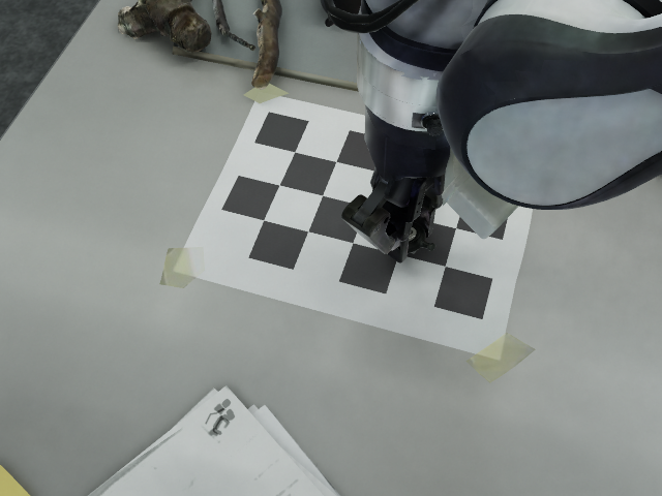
The distance between the lens and the thinner brown branch at pixel (269, 10) is 32.2 inches.
Of the two, the spot at pixel (520, 339) and the thin twig at pixel (220, 10), the farther is the thin twig at pixel (220, 10).
Checking the thick brown branch at pixel (144, 20) against the spot at pixel (207, 421), the farther from the camera turns out to be the thick brown branch at pixel (144, 20).
From the thick brown branch at pixel (144, 20) to the thin twig at pixel (220, 10) it is 3.1 inches.
The spot at pixel (438, 330) and the spot at pixel (179, 83) differ in depth, and the closer of them is the spot at pixel (438, 330).
The distance from the thinner brown branch at pixel (269, 10) to the spot at pixel (341, 187) is 8.6 inches.
Given the spot at pixel (281, 57) and the spot at pixel (59, 335), the farther one from the lens is the spot at pixel (281, 57).
The spot at pixel (341, 187) has a depth from the camera of 28.6 inches.
